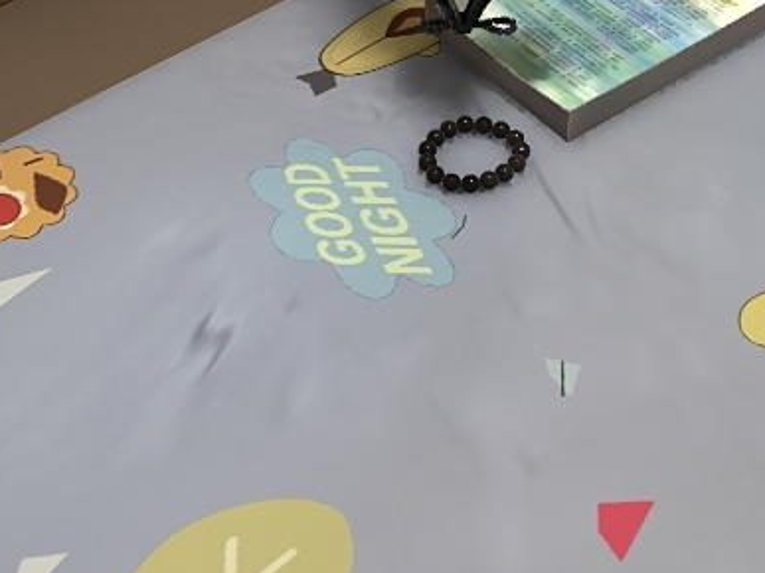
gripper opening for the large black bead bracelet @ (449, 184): 3.5 inches
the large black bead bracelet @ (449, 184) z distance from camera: 41.1 inches
